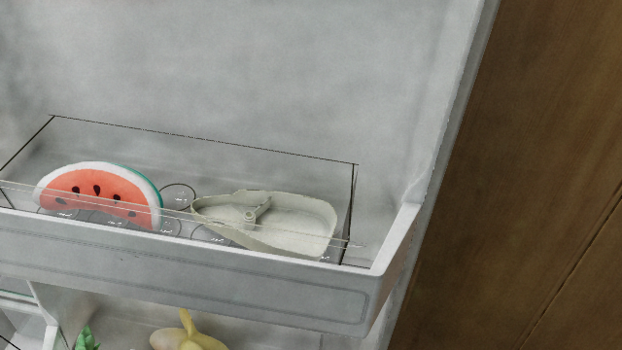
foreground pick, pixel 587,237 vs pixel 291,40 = pixel 291,40
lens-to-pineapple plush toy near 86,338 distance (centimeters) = 68
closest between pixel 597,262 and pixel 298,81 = pixel 298,81
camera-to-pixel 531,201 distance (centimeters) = 74
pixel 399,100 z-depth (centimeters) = 48
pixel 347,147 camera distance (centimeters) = 53
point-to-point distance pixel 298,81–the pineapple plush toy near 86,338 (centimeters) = 47
